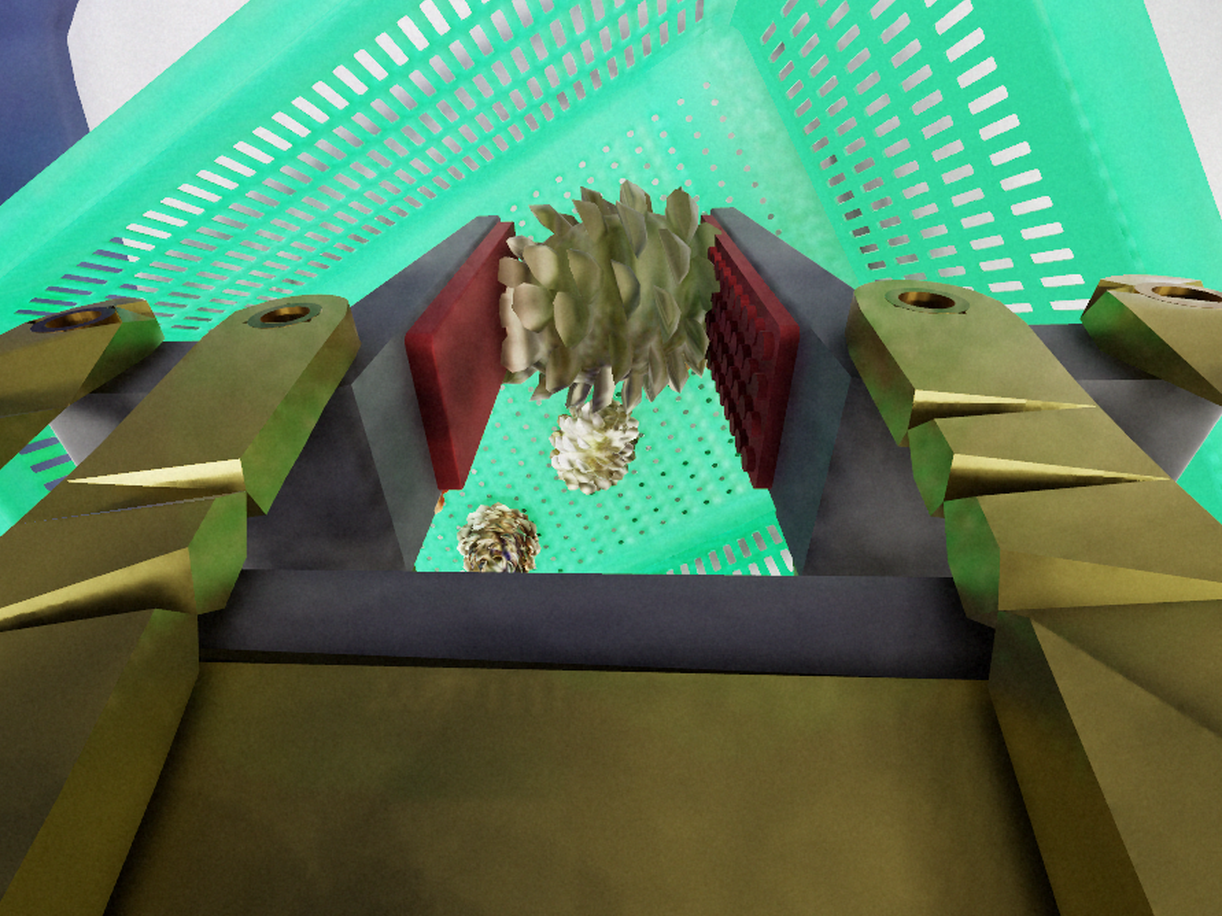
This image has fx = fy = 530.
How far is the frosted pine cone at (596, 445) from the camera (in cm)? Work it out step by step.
Actual size: about 4.1 cm
Edge pixels: (551, 463), (637, 429)
Size in pixels = sqrt((637 - 551)^2 + (463 - 429)^2) = 92 px
Depth = focal length * actual size / size in pixels = 530 * 4.1 / 92 = 23.6 cm
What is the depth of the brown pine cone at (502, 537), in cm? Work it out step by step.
Actual size: about 4.0 cm
Edge pixels: (456, 536), (538, 538)
Size in pixels = sqrt((538 - 456)^2 + (538 - 536)^2) = 82 px
Depth = focal length * actual size / size in pixels = 530 * 4.0 / 82 = 25.9 cm
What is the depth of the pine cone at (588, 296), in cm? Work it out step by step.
Actual size: about 3.5 cm
Edge pixels: (502, 294), (710, 299)
Size in pixels = sqrt((710 - 502)^2 + (299 - 294)^2) = 208 px
Depth = focal length * actual size / size in pixels = 530 * 3.5 / 208 = 8.9 cm
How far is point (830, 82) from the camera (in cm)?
21.4
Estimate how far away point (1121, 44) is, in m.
0.11
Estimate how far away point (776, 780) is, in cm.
1.8
